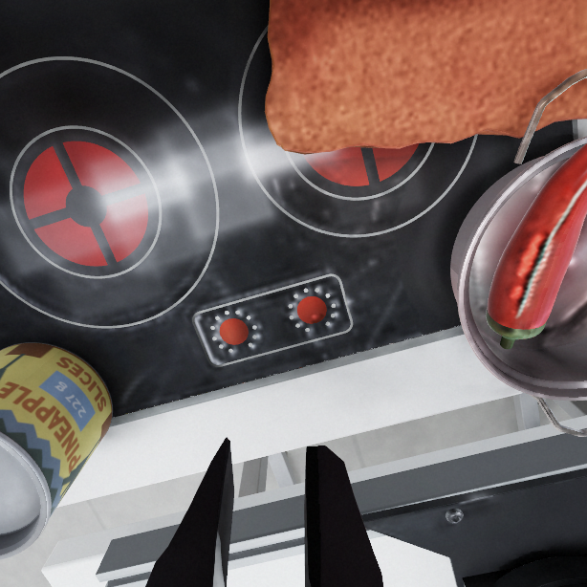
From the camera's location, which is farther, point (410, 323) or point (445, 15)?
point (410, 323)

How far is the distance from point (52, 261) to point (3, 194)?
3.1 centimetres

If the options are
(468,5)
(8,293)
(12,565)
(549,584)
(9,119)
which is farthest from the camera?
(12,565)

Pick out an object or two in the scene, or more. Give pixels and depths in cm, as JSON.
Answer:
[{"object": "red chili pepper", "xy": [539, 281], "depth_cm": 13.9}, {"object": "can", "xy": [3, 388], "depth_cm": 14.7}]

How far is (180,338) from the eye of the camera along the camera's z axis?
17.9cm

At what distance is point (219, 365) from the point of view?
0.183m

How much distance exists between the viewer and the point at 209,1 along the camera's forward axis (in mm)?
135

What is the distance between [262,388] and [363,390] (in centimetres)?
5.0

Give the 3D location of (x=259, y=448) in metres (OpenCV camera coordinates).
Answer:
(-0.018, 0.080, 0.208)

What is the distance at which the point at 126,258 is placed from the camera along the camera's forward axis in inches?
6.55

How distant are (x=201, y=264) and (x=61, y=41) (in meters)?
0.094

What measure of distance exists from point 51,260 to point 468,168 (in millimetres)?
174

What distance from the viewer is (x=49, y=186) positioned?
0.513ft

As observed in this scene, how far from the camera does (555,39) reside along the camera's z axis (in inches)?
5.15

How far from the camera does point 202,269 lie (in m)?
0.168

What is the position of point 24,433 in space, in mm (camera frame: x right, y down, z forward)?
(-94, 49, 138)

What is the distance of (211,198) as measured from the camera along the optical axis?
0.158 m

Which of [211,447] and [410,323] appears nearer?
[410,323]
